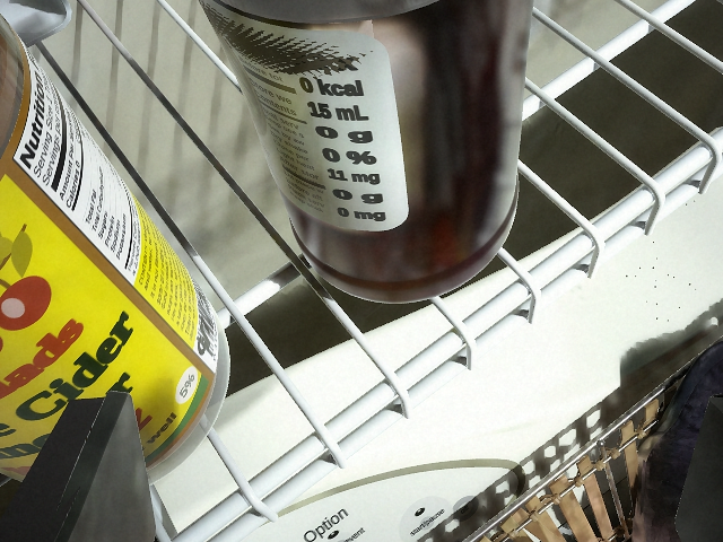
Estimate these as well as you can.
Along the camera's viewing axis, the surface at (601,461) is 0.408 m out.
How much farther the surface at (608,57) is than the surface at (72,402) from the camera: 0.184 m.
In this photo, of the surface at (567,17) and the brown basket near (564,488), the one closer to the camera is the brown basket near (564,488).
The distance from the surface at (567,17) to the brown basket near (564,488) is 0.509 m.
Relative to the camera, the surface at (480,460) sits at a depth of 0.410 m.
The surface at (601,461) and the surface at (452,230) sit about 0.269 m from each other.
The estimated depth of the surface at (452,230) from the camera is 0.189 m.
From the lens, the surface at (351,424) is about 0.213 m away.
